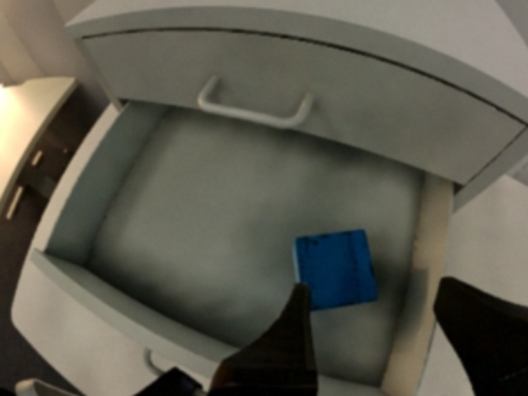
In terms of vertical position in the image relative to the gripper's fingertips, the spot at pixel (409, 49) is further up.
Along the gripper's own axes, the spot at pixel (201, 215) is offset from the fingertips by 4.9in left, 0.2in up and 4.7in forward.
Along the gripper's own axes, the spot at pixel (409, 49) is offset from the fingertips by 0.5in right, 4.6in up and 0.5in forward.
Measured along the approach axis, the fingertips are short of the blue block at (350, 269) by 1.8in.
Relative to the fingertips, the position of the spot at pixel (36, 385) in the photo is lower.
